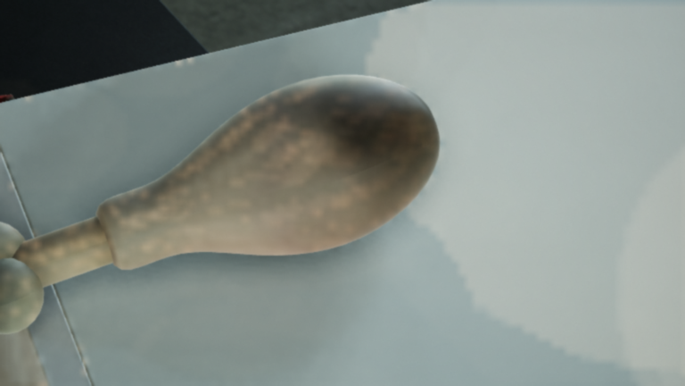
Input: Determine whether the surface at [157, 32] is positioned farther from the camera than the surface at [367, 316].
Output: Yes.
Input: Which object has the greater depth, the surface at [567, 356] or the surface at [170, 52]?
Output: surface at [170, 52]
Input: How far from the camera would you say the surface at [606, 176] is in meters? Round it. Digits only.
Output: 0.49
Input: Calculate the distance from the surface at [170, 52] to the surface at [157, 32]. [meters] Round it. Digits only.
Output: 0.02
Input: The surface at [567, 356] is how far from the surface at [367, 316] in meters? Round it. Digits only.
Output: 0.05
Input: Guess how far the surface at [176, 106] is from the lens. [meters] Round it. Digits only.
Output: 0.49
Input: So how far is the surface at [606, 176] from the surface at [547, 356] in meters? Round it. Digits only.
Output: 0.06
